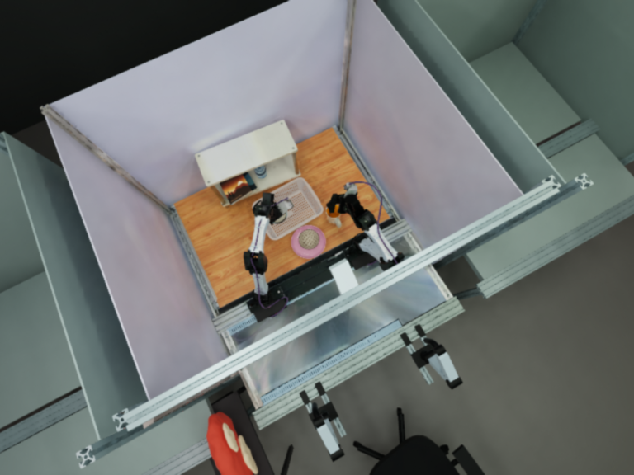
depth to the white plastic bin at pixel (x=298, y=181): 2.0m
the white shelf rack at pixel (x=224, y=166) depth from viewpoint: 1.7m
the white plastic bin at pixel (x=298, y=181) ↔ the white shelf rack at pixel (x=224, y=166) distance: 0.4m
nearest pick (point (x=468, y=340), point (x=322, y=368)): point (x=322, y=368)
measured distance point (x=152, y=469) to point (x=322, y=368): 1.0m
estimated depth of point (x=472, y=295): 2.0m
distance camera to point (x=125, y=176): 1.6m
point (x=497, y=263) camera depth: 1.9m
